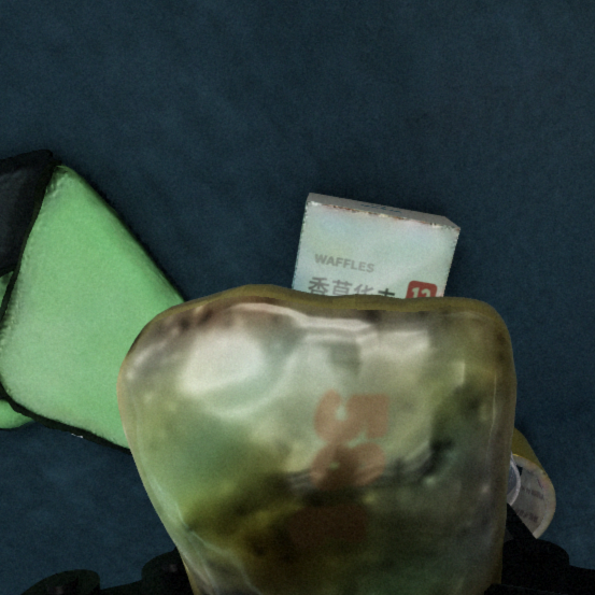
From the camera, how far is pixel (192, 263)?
Approx. 40.7 centimeters
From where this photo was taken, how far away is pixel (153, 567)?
Approx. 10.4 centimeters
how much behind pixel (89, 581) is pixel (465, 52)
Approx. 25.6 centimeters
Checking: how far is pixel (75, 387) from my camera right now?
Approx. 40.8 centimeters
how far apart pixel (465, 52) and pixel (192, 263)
Approx. 23.4 centimeters
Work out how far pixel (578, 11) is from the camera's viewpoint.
Approx. 34.5 centimeters
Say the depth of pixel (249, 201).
Approx. 39.2 centimeters
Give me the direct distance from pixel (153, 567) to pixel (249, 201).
Approx. 31.1 centimeters
